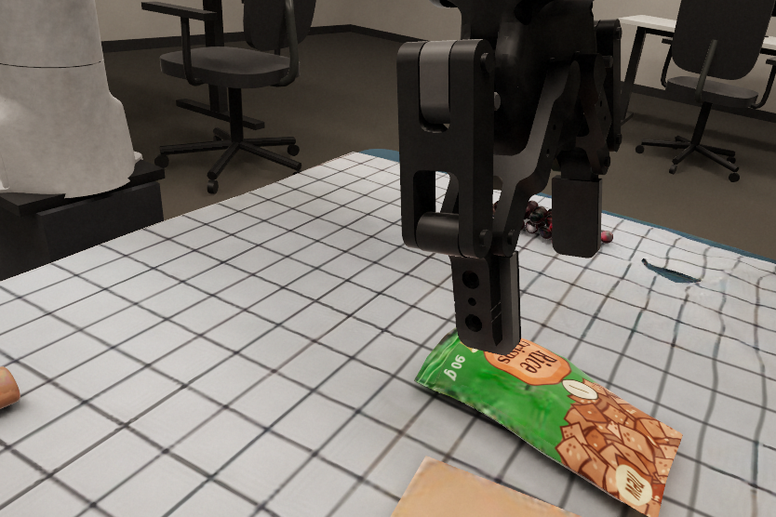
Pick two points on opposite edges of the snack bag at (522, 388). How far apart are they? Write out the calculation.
Real span ≈ 20.2 cm
Edges: (440, 340), (668, 473)
Apparent span = √((668 - 440)² + (473 - 340)²) = 264 px
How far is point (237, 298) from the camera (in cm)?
53.9
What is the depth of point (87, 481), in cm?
35.2
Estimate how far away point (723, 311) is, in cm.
63.0
